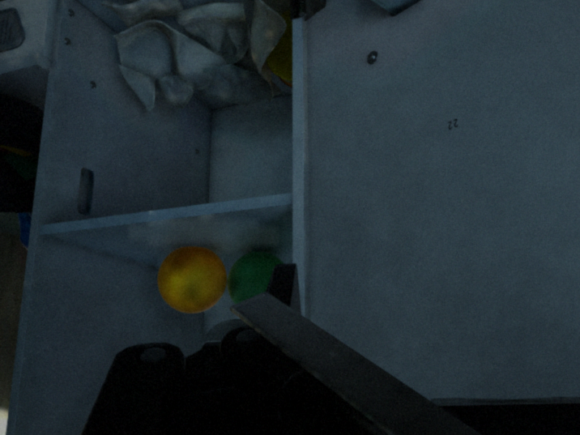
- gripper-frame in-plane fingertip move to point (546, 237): right 66 millimetres; down 24 millimetres
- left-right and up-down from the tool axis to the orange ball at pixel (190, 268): left 163 millimetres; down 139 millimetres
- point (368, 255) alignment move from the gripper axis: left 12 millimetres; down 64 millimetres
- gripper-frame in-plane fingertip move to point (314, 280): left 46 millimetres; down 94 millimetres
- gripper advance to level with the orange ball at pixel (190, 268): 303 millimetres
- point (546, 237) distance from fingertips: 116 millimetres
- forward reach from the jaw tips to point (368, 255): 164 millimetres
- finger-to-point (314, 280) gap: 215 millimetres
